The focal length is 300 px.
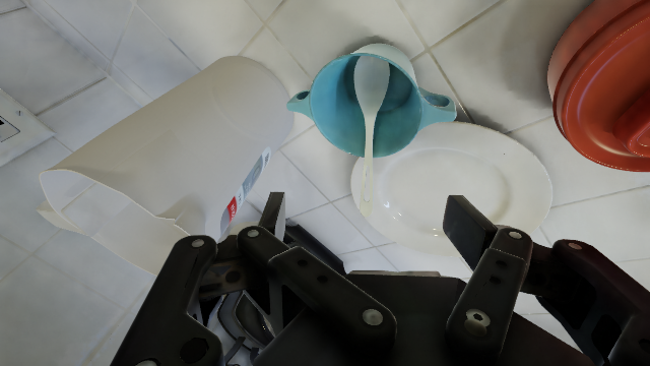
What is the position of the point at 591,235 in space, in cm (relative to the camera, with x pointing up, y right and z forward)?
(-5.9, 30.1, 33.8)

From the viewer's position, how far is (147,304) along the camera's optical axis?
3.11 inches

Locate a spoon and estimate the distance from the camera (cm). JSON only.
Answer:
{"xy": [378, 80], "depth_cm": 27.9}

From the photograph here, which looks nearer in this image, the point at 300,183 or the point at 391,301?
the point at 391,301

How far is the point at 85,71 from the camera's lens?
0.40m

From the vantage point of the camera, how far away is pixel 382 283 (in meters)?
0.09

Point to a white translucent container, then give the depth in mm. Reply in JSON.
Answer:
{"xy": [207, 117], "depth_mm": 250}

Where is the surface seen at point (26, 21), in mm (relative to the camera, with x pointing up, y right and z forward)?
(201, -372, 374)

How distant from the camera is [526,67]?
0.814 ft

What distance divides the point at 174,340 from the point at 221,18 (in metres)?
0.32

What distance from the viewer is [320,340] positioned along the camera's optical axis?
7.4 centimetres

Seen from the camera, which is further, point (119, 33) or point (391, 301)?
point (119, 33)

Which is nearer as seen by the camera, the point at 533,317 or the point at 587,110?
the point at 587,110

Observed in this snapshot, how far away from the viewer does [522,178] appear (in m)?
0.30

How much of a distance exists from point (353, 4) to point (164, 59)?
0.25m

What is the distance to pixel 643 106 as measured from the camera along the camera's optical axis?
7.37 inches

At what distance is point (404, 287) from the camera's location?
0.09 metres

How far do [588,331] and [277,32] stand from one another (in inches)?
12.24

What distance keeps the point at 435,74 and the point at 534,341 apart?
0.25m
